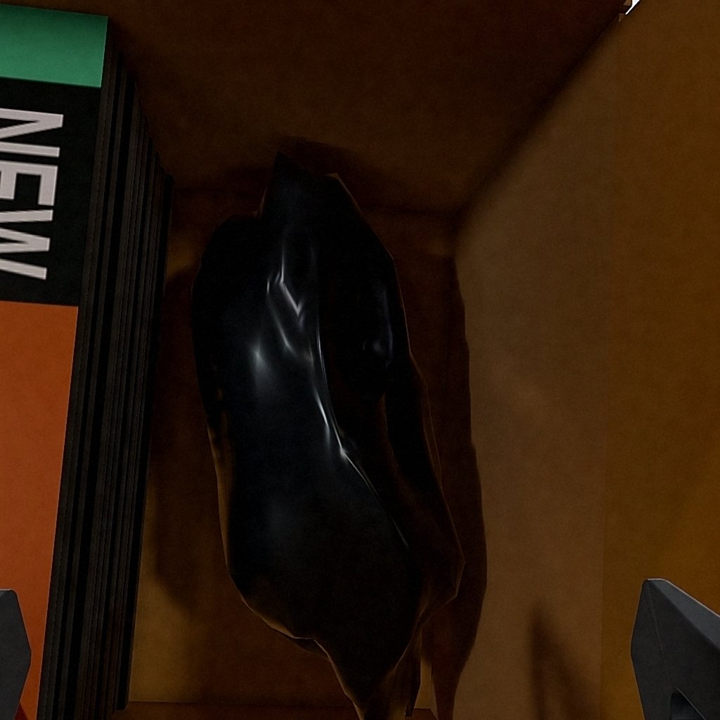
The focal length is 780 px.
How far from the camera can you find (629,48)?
228mm

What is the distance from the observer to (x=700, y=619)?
0.094 m

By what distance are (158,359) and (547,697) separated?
0.825 feet

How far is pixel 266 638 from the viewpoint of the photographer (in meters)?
0.413

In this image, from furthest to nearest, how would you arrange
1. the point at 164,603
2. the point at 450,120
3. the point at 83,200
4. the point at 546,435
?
the point at 164,603 → the point at 450,120 → the point at 546,435 → the point at 83,200

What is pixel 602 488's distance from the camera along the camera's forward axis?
22.4cm

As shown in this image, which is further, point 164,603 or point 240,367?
point 164,603

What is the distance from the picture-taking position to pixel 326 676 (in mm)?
414

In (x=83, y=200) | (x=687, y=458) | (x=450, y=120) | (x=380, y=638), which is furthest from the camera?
(x=450, y=120)

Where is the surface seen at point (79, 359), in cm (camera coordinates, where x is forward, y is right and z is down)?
(25.2, -9.1, 0.0)

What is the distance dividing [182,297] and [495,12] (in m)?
0.242

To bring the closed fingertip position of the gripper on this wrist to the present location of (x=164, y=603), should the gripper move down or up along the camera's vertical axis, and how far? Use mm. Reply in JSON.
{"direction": "down", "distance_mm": 90}

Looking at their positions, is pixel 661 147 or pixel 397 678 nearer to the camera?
pixel 661 147

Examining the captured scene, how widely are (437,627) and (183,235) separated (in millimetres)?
252

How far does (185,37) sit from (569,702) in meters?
0.249

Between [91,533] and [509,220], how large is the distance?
0.208 m

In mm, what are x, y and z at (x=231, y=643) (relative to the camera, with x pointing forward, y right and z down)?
(411, -67, 149)

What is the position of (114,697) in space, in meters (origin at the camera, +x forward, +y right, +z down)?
(0.371, -0.116, 0.160)

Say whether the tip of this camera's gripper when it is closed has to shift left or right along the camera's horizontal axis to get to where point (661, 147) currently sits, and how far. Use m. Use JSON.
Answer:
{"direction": "right", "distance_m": 0.084}

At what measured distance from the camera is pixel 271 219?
325 mm

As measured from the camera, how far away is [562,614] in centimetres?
24.7

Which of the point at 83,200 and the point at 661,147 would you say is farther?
the point at 83,200

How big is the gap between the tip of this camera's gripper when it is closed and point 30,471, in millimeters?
159

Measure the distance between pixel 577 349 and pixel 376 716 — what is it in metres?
0.172

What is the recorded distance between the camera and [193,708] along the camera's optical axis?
0.396 meters

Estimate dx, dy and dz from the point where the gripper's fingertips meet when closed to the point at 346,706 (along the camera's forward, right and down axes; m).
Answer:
(0.299, -0.002, 0.145)

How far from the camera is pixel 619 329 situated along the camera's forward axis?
8.69 inches
